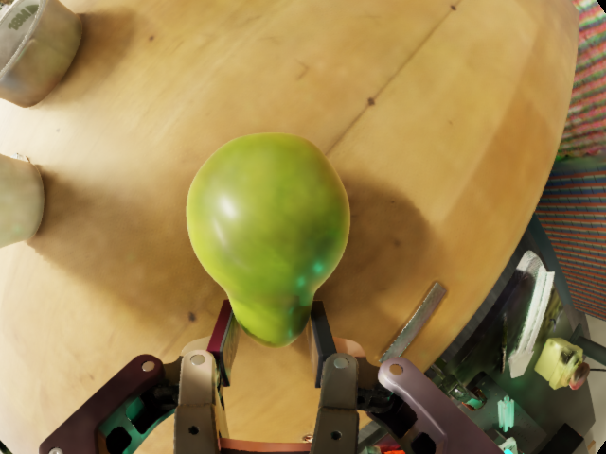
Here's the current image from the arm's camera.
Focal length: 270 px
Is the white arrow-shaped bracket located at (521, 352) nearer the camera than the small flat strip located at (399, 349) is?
No.

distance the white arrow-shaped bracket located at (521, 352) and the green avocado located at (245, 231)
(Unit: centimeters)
41.9 centimeters.

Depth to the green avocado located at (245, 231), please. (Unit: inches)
2.9 inches.

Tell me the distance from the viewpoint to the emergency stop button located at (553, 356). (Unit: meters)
0.243 meters.

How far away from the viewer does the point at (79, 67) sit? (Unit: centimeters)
12.0 centimeters.

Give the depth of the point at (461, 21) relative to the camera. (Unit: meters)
0.136 meters.

